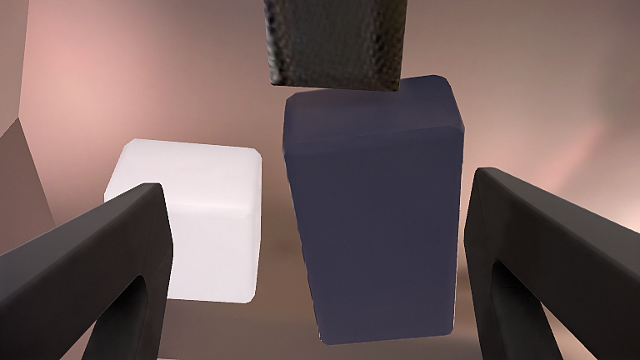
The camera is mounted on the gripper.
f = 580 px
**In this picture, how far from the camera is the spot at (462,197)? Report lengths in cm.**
Approx. 19 cm

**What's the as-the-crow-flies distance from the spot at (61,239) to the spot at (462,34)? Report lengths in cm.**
Approx. 12 cm

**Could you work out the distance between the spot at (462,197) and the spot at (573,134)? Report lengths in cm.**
Approx. 4 cm

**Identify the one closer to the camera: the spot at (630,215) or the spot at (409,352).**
The spot at (630,215)

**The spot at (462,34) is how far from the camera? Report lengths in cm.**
Approx. 15 cm

